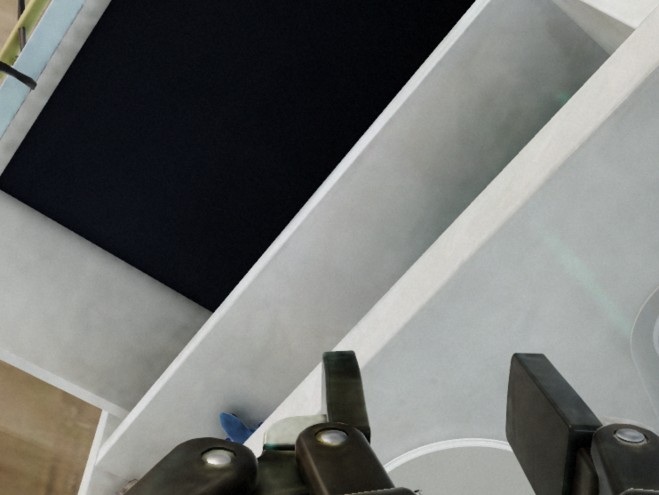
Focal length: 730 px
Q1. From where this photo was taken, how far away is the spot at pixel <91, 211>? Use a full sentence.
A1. The spot at pixel <91, 211> appears at a camera distance of 806 mm.

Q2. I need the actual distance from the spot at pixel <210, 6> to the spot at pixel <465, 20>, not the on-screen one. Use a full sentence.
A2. The 3D distance between the spot at pixel <210, 6> and the spot at pixel <465, 20> comes to 322 mm.

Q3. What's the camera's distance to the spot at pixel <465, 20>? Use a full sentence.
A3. The range from the camera to the spot at pixel <465, 20> is 474 mm.

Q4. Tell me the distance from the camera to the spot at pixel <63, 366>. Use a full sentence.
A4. The range from the camera to the spot at pixel <63, 366> is 655 mm.

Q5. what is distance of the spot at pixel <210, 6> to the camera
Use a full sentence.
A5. The spot at pixel <210, 6> lies at roughly 707 mm from the camera.

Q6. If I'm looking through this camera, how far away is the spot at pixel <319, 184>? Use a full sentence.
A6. The estimated depth of the spot at pixel <319, 184> from the camera is 809 mm.

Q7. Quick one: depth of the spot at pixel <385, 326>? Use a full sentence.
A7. Seen from the camera, the spot at pixel <385, 326> lies at a depth of 340 mm.

